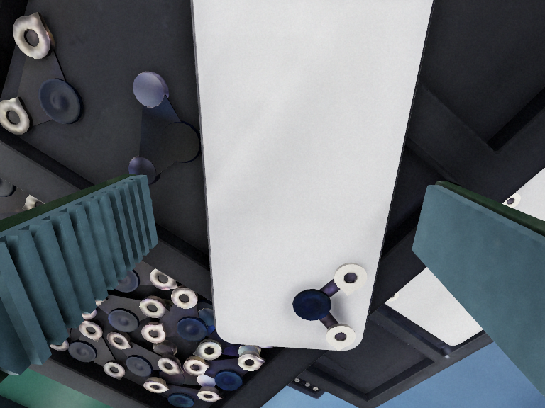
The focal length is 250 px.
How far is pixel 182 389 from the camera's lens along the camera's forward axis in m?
0.16

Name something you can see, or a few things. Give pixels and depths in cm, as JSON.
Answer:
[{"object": "white phone", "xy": [279, 269], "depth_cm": 10.9}]

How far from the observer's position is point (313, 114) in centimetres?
8.6

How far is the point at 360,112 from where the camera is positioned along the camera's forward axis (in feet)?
0.28

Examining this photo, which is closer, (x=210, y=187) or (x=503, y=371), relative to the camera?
(x=210, y=187)

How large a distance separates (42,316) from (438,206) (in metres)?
0.09

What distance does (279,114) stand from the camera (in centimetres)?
8.7

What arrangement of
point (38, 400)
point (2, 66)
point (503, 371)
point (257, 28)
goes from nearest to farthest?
point (257, 28)
point (2, 66)
point (38, 400)
point (503, 371)

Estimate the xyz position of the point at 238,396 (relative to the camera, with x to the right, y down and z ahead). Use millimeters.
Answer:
(-21, 119, 153)

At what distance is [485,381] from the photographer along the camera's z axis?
4.088 feet

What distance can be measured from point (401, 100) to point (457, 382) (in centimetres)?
174.5

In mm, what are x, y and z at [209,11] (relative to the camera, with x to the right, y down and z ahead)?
(-19, -60, 77)

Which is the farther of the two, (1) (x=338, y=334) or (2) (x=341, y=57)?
(1) (x=338, y=334)

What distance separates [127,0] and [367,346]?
340mm

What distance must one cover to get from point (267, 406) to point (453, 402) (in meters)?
0.98

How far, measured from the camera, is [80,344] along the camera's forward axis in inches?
6.01

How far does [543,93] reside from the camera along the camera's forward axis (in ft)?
0.31

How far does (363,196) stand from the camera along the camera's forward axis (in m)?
0.10
